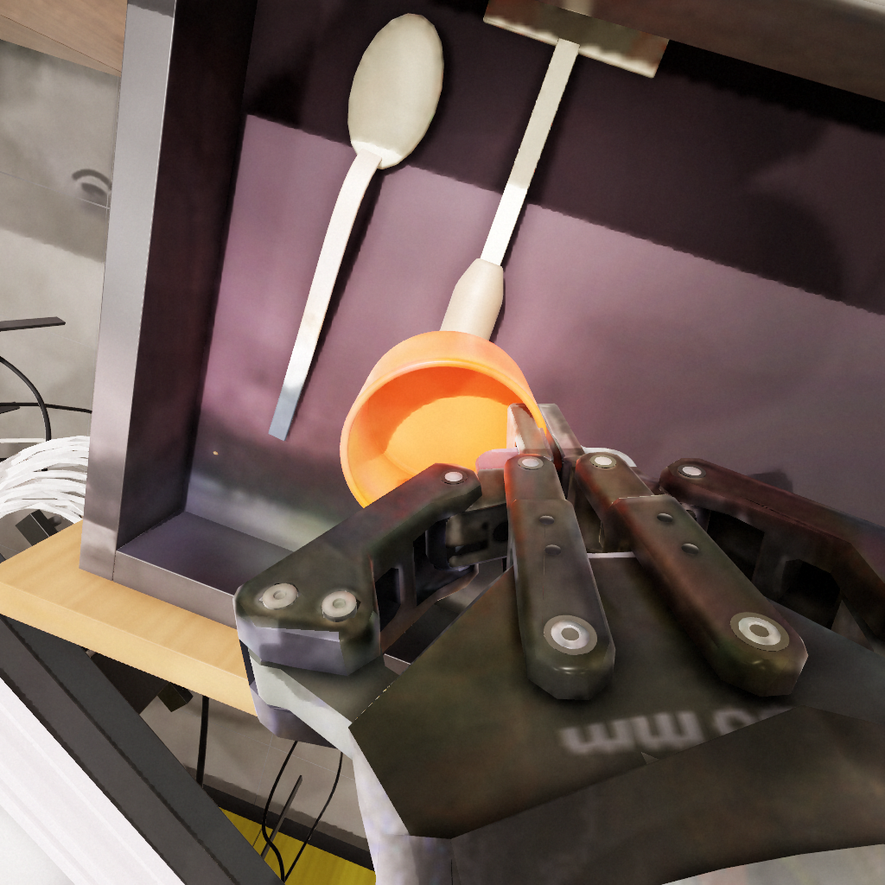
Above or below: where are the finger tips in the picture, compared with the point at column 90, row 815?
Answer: Above
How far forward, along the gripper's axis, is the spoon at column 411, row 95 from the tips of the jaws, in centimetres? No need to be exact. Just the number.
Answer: 11
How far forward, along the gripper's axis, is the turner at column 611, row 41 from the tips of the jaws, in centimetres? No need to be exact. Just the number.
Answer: 10
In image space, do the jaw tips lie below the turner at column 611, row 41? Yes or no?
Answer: Yes
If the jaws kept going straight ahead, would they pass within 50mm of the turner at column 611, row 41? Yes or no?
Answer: No
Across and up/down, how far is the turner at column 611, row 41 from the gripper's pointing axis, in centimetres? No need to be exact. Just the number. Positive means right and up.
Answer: 4, 12
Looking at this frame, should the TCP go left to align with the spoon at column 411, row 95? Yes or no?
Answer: Yes
